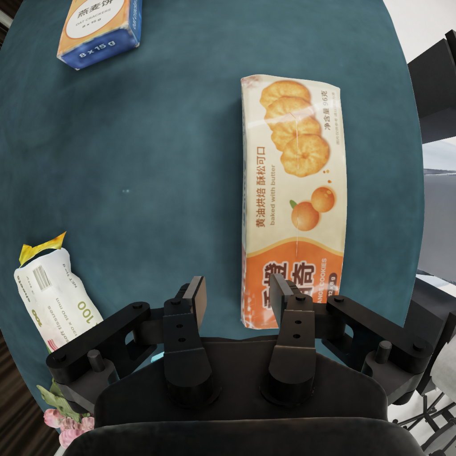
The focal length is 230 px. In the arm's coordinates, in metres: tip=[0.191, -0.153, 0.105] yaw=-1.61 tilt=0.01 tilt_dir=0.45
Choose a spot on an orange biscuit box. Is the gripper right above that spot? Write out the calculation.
Orange biscuit box: pixel (297, 203)
Where the gripper would land: (237, 257)
Error right in the image ~ 0.049 m
Error up in the image ~ 0.055 m
Image right, in the arm's axes = (cos(yaw), sin(yaw)) = (cos(-1.61), sin(-1.61)) = (-0.039, -0.999)
Image up, in the arm's axes = (-sin(yaw), cos(yaw)) = (0.999, -0.039)
Move = error right * image right + error up * image up = 0.049 * (-0.039, -0.999) + 0.055 * (0.999, -0.039) = (0.053, -0.051) m
Goal = tip + move = (0.191, -0.153) + (0.053, -0.051) = (0.244, -0.204) m
Distance to move = sqrt(0.053**2 + (-0.051)**2) = 0.074 m
Lined up (within 0.02 m)? 0.074 >= 0.02, so no
